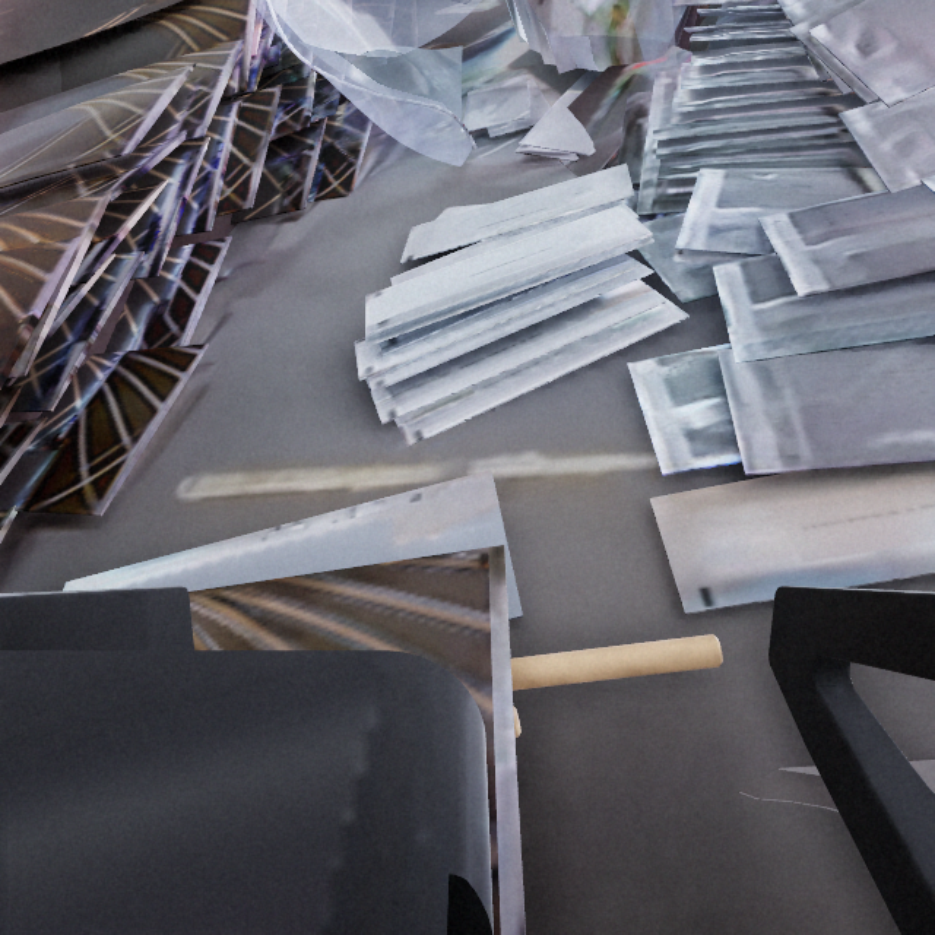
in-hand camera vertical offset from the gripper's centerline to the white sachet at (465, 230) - Up: 8.3 cm.
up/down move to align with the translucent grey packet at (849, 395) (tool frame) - Up: 3.2 cm.
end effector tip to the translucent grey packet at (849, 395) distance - 11.1 cm.
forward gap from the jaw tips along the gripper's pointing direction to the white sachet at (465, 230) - 18.9 cm.
